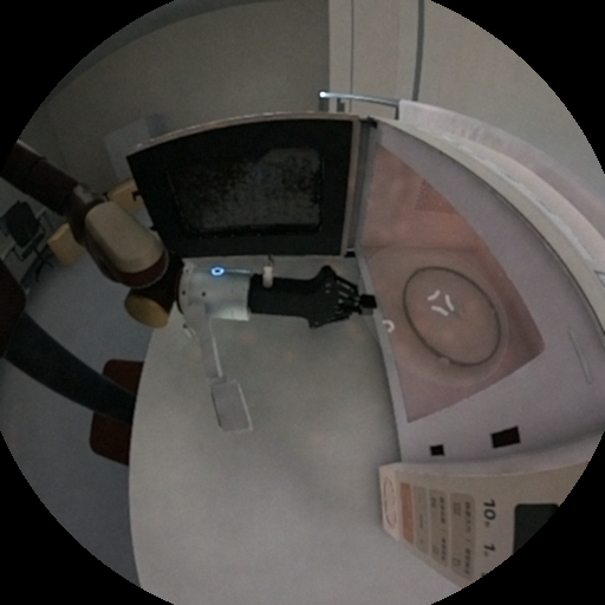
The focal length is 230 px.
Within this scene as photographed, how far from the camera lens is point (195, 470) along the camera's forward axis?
0.204 meters

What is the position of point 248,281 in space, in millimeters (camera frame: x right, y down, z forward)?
(-57, -22, 233)

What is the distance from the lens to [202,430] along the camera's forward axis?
238 mm

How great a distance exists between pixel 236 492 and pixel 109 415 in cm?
63.6

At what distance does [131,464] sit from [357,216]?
0.523 m

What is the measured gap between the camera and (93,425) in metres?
0.577

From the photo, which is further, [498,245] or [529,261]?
[498,245]

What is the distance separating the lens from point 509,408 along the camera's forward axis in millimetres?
73

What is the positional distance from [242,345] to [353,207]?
27.6 cm

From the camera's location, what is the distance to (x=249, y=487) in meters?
0.197

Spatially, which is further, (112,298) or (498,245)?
(112,298)

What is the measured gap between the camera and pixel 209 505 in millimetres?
177

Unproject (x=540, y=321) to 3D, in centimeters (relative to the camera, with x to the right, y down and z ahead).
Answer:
(10.6, 0.9, 6.0)

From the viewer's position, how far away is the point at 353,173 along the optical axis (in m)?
0.277

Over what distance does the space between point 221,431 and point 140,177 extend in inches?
15.78

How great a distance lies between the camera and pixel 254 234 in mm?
371

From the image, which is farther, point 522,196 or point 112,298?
point 112,298

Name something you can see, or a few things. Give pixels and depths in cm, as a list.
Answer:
- glass turntable (428,288): 29.0 cm
